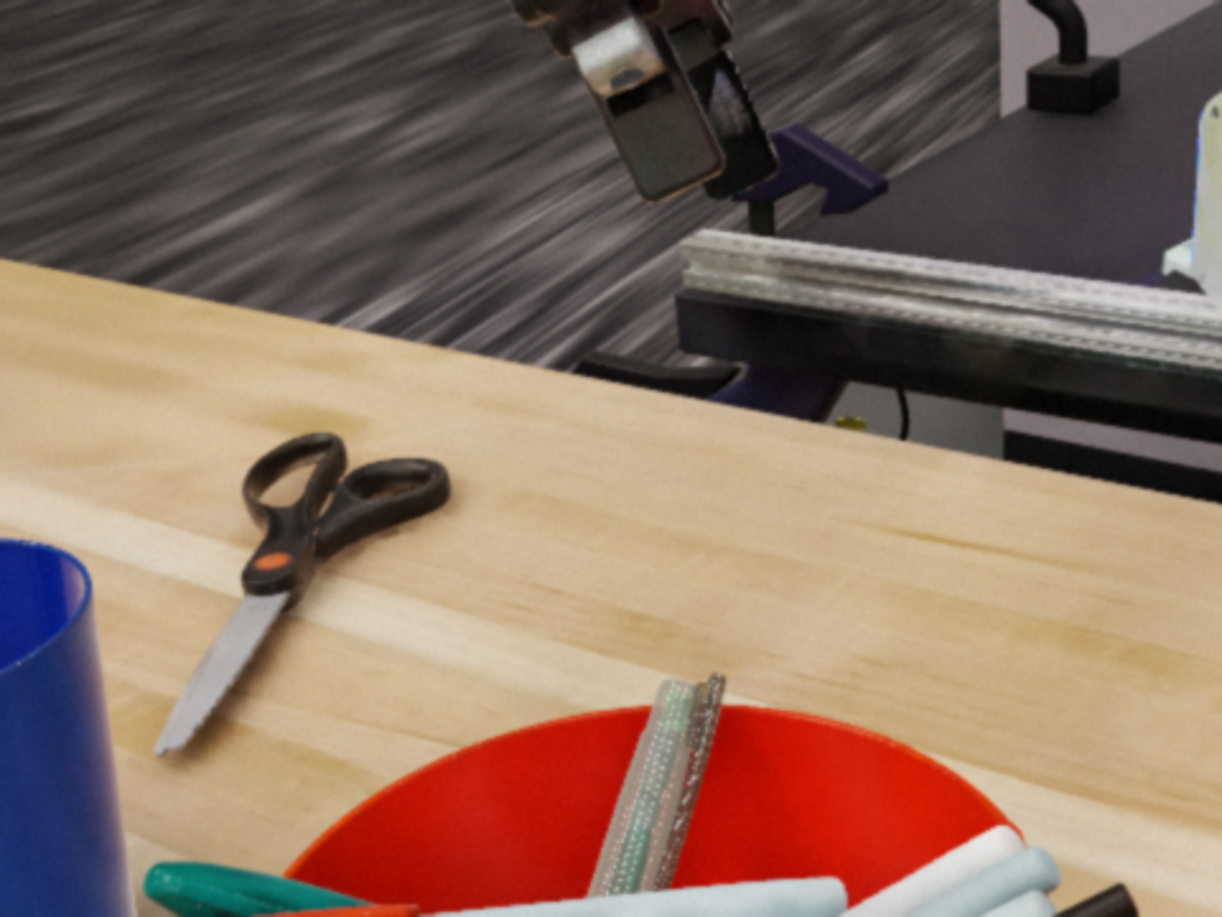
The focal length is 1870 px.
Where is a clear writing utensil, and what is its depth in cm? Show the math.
Position in the image: (642, 818)
Edges: (626, 777), (697, 799)
Apparent size = √((697 - 626)² + (799 - 777)²) = 74 px
Physical size ≈ 1.4 cm
Distance = focal length × physical size / apparent size = 1870 × 1.4 / 74 = 35.4 cm
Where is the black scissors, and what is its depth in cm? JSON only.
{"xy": [260, 576], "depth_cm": 59.2}
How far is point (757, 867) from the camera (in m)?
0.39
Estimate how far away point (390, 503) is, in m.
0.65
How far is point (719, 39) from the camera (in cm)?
52.1
